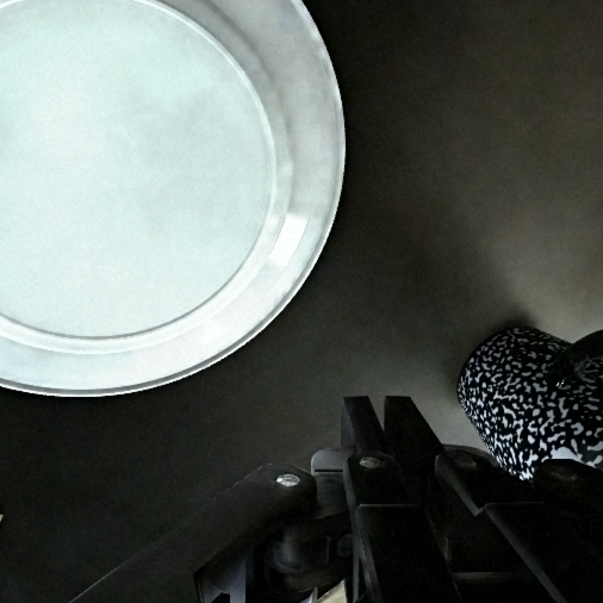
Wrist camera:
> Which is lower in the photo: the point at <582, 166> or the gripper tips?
The gripper tips
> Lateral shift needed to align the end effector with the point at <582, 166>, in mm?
122 mm right
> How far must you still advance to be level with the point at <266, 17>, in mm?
54 mm
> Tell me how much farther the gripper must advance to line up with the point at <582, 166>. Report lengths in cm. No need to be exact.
12 cm
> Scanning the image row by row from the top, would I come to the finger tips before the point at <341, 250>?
No
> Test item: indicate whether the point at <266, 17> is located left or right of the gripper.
Left
